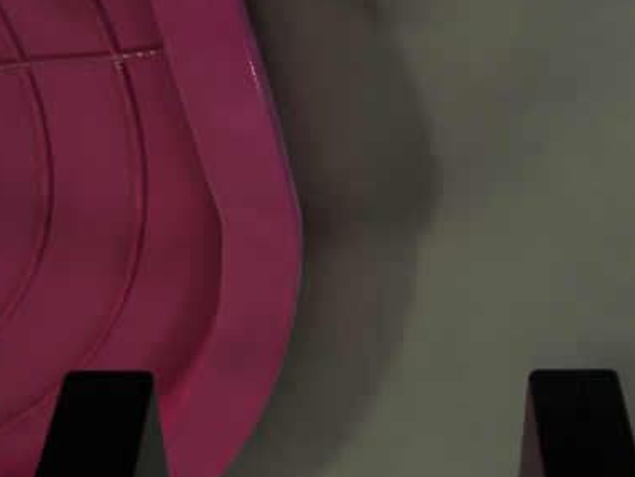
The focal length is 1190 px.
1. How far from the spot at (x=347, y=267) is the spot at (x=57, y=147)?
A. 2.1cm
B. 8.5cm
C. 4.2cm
C.
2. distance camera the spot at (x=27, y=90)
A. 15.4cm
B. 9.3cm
A.
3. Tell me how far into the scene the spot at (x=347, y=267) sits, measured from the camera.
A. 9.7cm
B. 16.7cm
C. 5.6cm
B.
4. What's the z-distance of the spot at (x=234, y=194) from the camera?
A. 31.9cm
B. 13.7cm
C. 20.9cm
B.
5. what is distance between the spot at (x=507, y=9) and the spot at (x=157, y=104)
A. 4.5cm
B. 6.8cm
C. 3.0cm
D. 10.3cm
A.
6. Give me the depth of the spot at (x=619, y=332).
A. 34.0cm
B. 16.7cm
B.
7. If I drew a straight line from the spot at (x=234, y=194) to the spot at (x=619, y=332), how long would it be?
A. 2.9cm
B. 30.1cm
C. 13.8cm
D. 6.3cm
D.
